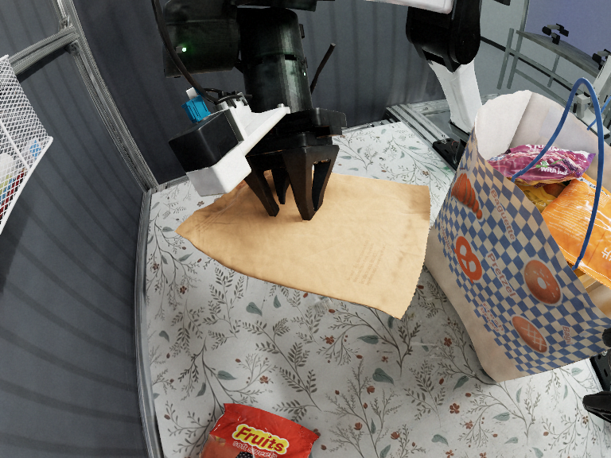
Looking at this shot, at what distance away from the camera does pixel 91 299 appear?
14.37 inches

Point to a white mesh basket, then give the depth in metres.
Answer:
(25, 180), 0.150 metres

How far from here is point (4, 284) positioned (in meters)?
0.188

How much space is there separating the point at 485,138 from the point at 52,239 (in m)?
0.592

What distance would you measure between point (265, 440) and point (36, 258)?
38.5 cm

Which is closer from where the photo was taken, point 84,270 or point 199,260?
point 84,270

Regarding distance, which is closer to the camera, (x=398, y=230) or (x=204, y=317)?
(x=398, y=230)

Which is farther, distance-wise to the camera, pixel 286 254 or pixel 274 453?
pixel 274 453

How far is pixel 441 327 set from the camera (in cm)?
38.9

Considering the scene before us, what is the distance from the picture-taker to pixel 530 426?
25.9 centimetres

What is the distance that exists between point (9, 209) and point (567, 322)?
0.447 m

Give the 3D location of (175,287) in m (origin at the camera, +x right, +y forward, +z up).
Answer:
(-0.241, 0.483, -0.108)

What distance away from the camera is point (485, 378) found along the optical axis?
0.326m

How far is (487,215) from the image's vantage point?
23.2 cm

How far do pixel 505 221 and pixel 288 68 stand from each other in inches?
8.95

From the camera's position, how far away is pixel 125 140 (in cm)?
57.8

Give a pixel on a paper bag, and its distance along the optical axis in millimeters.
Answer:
(492,266), 240 millimeters

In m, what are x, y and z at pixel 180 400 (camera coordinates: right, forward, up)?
(-0.194, 0.355, -0.265)

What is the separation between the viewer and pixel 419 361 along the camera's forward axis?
0.364 meters
